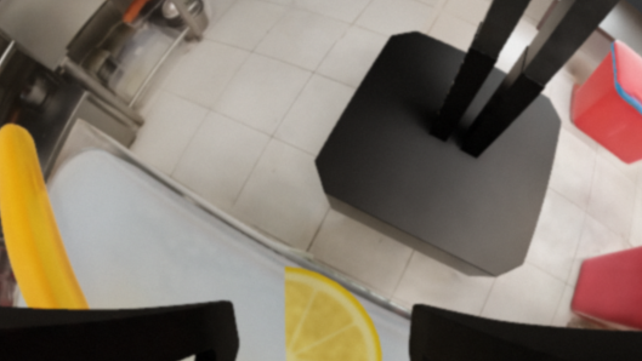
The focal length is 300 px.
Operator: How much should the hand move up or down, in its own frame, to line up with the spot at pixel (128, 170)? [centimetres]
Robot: up: 4.2
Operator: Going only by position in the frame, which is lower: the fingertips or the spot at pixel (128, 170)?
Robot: the fingertips
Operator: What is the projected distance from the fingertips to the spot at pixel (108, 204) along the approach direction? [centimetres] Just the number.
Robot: 2.7
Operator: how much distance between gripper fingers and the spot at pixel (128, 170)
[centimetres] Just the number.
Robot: 9.9
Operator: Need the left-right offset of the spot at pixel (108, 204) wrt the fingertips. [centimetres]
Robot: left: 9.0
